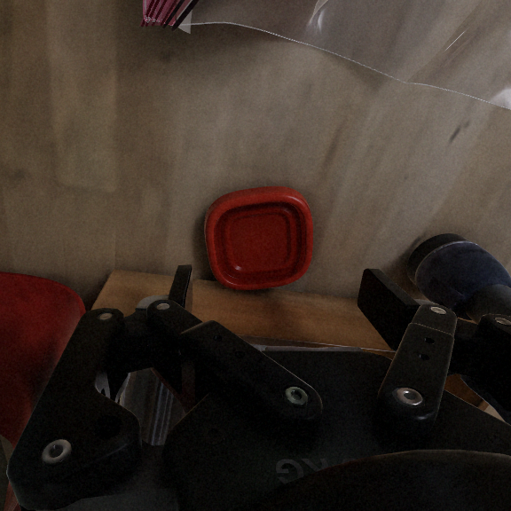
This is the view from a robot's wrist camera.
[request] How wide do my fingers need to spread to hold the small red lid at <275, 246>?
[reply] 0.066 m
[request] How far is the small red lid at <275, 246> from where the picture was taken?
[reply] 0.206 m
